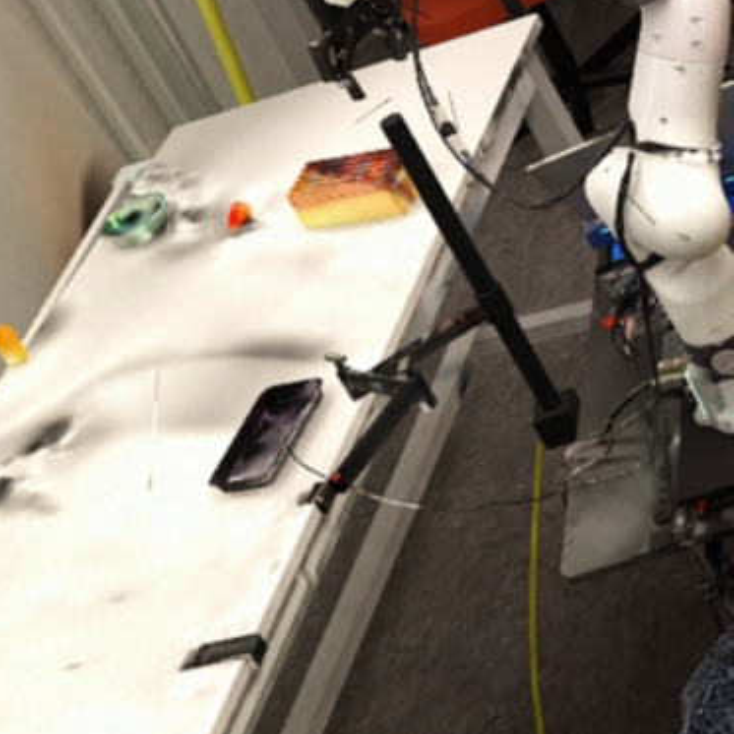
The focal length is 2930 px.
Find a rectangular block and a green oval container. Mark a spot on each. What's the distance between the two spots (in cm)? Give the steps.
Rectangular block: pixel (361, 172), depth ≈ 487.4 cm
Green oval container: pixel (140, 227), depth ≈ 527.5 cm
Difference across the image ≈ 36.8 cm
Depth difference = 527.5 − 487.4 = 40.1 cm
Total distance = √(difference across the image² + depth difference²) = √(36.8² + 40.1²) = 54.4 cm
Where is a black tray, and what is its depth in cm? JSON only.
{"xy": [248, 471], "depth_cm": 443.0}
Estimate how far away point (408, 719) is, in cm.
510.7
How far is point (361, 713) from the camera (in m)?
5.20
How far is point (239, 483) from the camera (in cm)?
436.9
